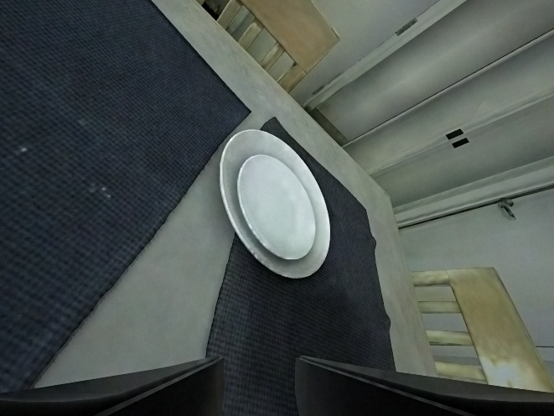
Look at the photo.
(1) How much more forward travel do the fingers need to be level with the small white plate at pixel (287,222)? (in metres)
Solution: 0.237 m.
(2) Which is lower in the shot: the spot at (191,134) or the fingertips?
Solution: The fingertips.
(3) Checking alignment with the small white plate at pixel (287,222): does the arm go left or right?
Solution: Right.
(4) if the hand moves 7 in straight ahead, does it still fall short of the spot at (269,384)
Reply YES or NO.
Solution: NO.
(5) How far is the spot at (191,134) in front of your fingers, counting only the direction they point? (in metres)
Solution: 0.220 m.
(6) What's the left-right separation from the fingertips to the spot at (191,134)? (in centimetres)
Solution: Left 7.2 cm.
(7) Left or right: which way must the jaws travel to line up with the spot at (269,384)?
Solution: Right.
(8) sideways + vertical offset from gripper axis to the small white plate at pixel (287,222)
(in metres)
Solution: Right 0.043 m; down 0.034 m.
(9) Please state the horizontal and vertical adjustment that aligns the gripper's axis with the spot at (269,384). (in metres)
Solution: Right 0.014 m; down 0.147 m.
